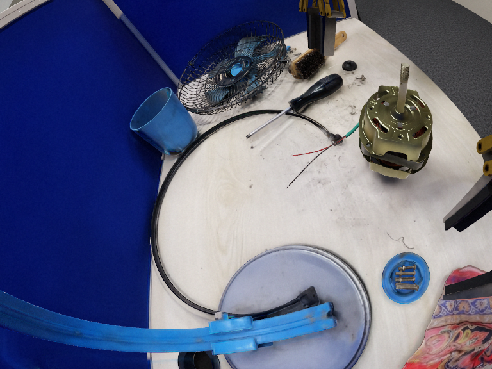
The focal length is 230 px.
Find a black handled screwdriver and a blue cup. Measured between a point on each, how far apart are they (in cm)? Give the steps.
Black handled screwdriver: at (316, 93), depth ≈ 38.1 cm
Blue cup: at (155, 123), depth ≈ 39.9 cm
Difference across the image ≈ 29.7 cm
Depth difference = 39.9 - 38.1 = 1.8 cm
Straight-line distance = √(difference across the image² + depth difference²) = √(29.7² + 1.8²) = 29.8 cm
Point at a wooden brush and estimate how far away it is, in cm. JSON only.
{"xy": [306, 67], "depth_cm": 42.9}
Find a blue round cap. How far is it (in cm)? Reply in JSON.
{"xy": [403, 296], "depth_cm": 20.1}
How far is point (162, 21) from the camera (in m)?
0.492
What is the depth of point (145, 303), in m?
0.340
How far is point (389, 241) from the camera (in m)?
0.242
